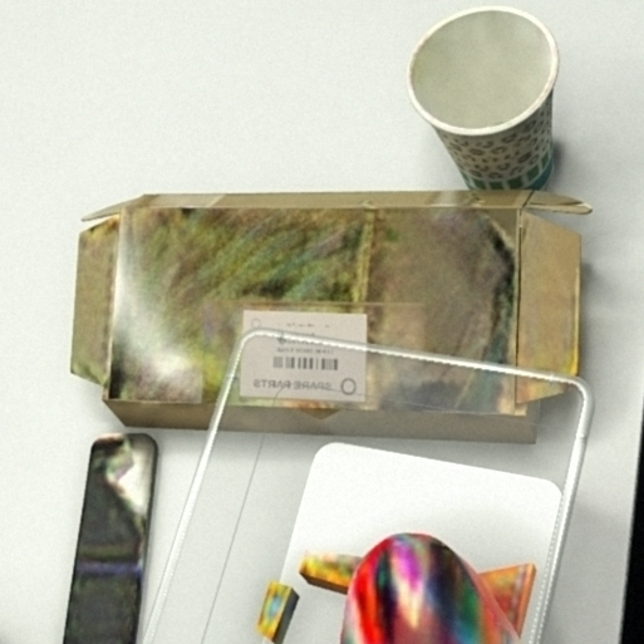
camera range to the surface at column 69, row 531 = 100.9 cm.
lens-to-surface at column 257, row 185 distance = 108.9 cm.
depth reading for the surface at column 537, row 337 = 93.0 cm.
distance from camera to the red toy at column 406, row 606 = 86.7 cm.
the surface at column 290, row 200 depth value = 99.2 cm.
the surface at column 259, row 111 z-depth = 111.5 cm.
